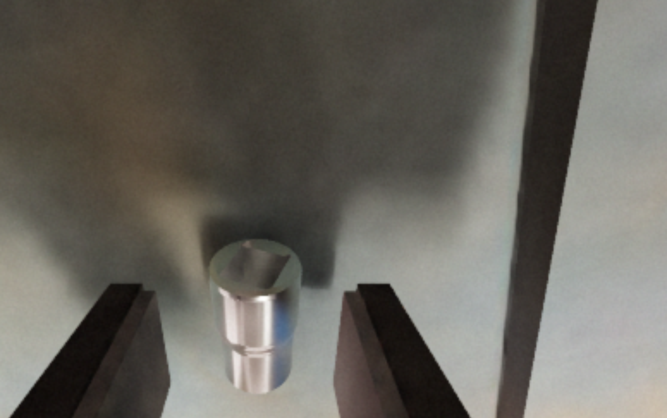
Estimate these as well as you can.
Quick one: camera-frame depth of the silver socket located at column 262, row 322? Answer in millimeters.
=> 77 mm
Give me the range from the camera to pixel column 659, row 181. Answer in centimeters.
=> 8.7 cm
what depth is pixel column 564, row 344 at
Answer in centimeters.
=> 11.0 cm
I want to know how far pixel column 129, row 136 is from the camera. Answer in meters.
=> 0.075 m
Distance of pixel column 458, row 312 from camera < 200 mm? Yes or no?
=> yes
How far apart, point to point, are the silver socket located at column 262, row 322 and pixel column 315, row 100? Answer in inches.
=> 1.9 in
